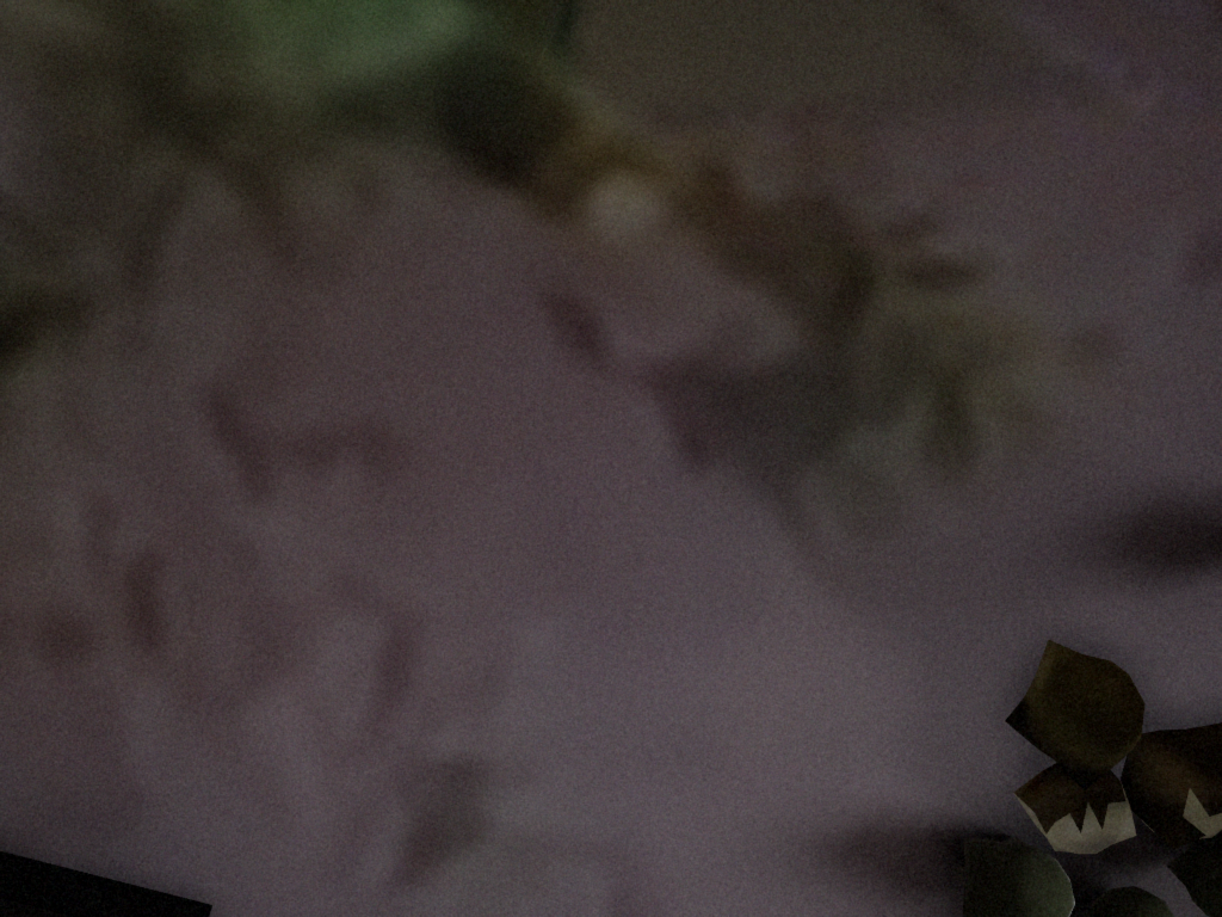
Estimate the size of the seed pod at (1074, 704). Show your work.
Actual size ≈ 1.4 cm
Edges: (1037, 672), (1129, 752)
Size in pixels = √((1129 − 1037)² + (752 − 672)²) = 122 px
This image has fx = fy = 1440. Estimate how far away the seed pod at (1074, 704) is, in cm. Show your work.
Distance = focal length × actual size ÷ size in pixels = 1440 × 1.4 ÷ 122 = 16.5 cm
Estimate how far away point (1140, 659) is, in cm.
18.0
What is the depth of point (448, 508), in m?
0.173
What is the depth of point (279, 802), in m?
0.192
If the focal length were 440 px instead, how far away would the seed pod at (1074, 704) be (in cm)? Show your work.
Distance = focal length × actual size ÷ size in pixels = 440 × 1.4 ÷ 122 = 5.0 cm
